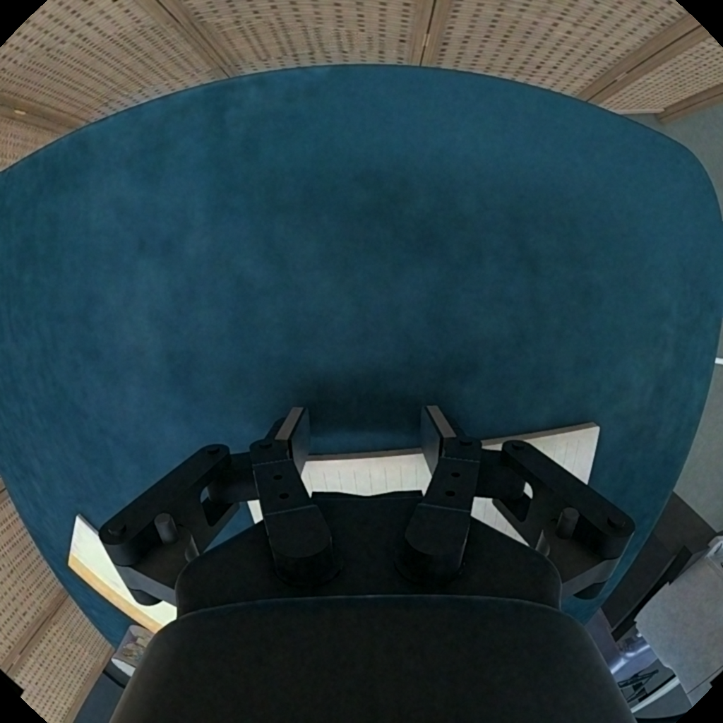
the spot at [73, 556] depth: 8.7 inches
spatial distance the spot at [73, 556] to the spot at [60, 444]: 6.8 inches
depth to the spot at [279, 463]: 3.5 inches
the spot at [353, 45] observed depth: 18.9 inches
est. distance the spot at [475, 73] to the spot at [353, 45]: 25.8 inches
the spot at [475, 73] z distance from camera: 4.5 inches
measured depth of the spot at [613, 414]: 6.2 inches
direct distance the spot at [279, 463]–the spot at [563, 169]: 7.2 inches
